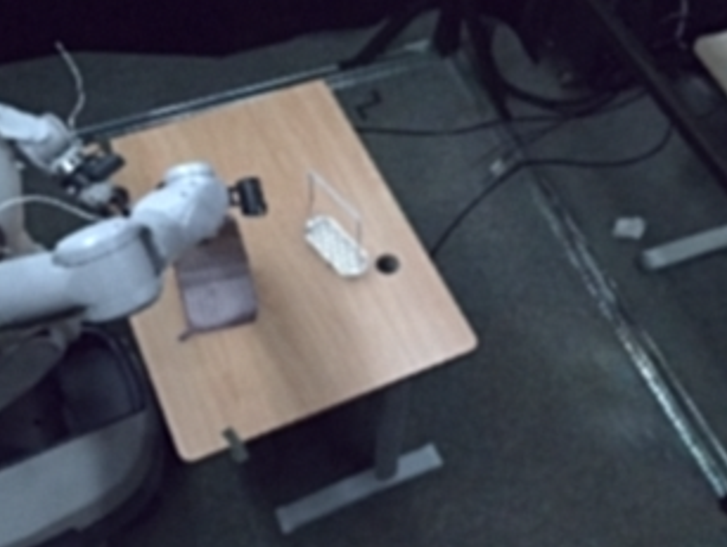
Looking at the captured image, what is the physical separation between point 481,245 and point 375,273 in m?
0.902

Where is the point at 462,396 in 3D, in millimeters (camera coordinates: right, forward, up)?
(266, 2398, -329)

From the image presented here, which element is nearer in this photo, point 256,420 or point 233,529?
point 256,420

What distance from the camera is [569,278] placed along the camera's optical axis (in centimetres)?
261.7

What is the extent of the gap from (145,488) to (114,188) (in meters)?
0.679

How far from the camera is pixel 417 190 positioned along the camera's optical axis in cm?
278.9

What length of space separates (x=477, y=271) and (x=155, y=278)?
1585 millimetres

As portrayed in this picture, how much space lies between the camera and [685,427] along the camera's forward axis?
2.318 meters

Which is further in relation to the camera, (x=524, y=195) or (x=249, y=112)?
(x=524, y=195)

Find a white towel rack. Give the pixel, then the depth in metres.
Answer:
[316, 228], 1.888 metres

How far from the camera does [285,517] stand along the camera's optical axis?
217.4 cm

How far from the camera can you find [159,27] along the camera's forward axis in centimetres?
300.4

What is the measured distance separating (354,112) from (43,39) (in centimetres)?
102.8

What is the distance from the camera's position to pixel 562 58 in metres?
3.129

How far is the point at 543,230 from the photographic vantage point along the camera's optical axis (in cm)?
271.2

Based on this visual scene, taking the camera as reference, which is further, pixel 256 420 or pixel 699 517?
pixel 699 517

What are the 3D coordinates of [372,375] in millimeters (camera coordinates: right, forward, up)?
(19, 1708, -193)

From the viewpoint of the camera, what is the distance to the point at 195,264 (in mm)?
1781
